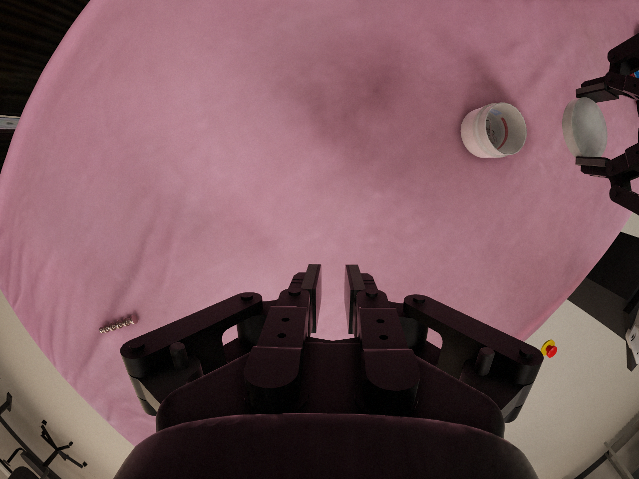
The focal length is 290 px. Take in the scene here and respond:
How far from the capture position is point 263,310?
11.2 cm

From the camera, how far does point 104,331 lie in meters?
0.31

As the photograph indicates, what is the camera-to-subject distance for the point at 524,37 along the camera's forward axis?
0.693 ft

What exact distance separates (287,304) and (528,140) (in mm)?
298

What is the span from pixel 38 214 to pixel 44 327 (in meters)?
0.21

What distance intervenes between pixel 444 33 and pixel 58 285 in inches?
23.01

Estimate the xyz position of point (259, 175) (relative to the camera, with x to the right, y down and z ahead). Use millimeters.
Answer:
(-56, -59, 264)

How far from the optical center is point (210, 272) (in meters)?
0.29

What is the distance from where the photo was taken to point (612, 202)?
0.25 metres

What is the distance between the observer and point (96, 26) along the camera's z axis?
220 mm

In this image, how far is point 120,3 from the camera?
8.42 inches

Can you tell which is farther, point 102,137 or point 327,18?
point 102,137

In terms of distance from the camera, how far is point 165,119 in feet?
0.83

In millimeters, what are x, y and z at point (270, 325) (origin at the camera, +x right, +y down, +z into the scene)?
(-14, 25, 82)

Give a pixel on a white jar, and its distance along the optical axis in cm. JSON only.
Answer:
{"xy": [502, 113], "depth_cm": 21.6}

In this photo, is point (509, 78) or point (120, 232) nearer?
point (509, 78)

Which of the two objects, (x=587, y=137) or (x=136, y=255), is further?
(x=136, y=255)

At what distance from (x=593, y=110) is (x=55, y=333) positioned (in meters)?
0.75
